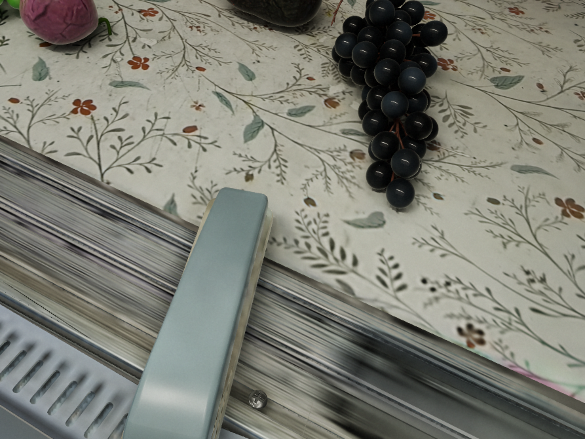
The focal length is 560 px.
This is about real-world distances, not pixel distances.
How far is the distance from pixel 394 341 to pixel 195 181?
16.0cm

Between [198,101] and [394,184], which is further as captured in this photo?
[198,101]

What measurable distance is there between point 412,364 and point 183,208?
0.163 meters

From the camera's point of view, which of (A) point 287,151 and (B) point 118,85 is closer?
(A) point 287,151

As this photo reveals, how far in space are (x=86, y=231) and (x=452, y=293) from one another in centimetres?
21.8

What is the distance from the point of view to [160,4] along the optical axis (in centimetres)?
49.5

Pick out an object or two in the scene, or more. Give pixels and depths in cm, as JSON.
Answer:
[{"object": "black grapes", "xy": [367, 56], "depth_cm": 38.5}, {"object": "purple fruit", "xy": [65, 4], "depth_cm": 40.5}, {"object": "light blue stapler", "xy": [184, 400], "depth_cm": 23.4}]

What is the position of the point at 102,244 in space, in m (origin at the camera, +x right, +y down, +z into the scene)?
(-0.111, 0.014, 0.326)

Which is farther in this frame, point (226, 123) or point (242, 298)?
point (226, 123)

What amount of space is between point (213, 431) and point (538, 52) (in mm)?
426

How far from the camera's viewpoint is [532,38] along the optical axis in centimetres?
50.8

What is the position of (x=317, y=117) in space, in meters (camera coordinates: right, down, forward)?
(0.018, -0.075, 0.414)

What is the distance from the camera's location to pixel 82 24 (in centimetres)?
42.1

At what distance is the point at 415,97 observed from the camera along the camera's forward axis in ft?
1.238

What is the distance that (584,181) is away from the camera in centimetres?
39.3

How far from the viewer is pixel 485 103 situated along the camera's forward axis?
1.448 ft

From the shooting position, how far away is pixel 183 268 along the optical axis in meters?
0.321

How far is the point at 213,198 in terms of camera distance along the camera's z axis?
34.1cm
